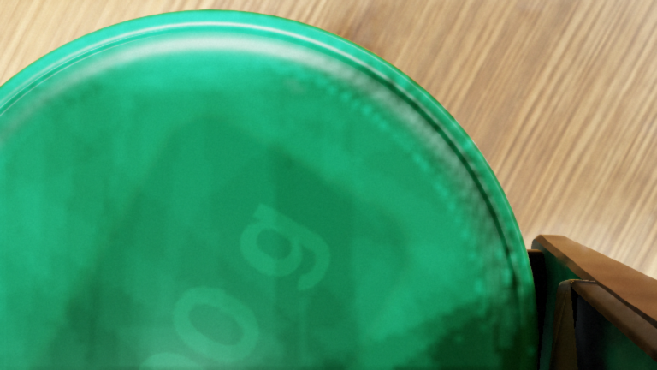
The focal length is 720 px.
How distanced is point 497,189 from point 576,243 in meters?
0.018

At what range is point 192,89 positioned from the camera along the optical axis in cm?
7.3

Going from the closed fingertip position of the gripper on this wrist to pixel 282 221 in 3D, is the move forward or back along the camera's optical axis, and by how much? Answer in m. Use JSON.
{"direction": "back", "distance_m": 0.020}

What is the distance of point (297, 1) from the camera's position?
18.0cm

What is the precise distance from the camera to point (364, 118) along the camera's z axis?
0.073m

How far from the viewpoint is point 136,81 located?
7.3 cm

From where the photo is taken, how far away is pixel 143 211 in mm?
73

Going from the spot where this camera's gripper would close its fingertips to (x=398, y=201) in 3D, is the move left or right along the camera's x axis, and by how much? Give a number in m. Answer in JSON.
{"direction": "right", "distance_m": 0.019}

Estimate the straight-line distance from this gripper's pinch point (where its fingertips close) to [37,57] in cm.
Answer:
11.5

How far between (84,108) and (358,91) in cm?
2.8

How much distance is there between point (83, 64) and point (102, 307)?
2.5cm

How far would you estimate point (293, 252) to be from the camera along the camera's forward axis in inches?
2.88

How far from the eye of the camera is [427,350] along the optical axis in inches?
2.88

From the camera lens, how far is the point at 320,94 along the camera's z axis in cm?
7.3

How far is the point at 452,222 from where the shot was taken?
0.073 metres

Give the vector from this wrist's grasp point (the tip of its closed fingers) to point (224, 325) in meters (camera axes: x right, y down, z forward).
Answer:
(0.001, 0.002, -0.020)

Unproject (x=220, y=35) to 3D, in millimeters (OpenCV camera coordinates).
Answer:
(-11, -15, 73)

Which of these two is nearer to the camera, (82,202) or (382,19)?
(82,202)

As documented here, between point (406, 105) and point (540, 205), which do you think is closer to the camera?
point (406, 105)

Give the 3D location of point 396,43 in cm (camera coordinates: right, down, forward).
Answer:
(1.7, -3.5, 18.0)

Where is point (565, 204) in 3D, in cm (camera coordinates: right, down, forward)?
(5.9, 0.5, 18.1)

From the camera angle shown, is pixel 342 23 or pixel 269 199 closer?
pixel 269 199

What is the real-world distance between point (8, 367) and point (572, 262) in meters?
0.059
